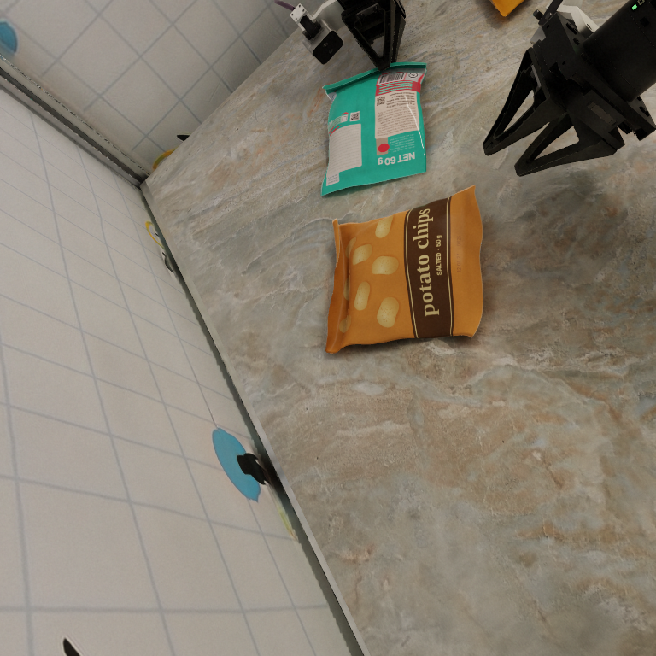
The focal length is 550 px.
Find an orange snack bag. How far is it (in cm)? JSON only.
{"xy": [436, 281], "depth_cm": 52.4}
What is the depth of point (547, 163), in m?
0.459
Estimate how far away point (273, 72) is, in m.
0.867
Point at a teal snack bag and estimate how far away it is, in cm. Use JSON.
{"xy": [358, 114], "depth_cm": 67.5}
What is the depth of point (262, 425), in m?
0.600
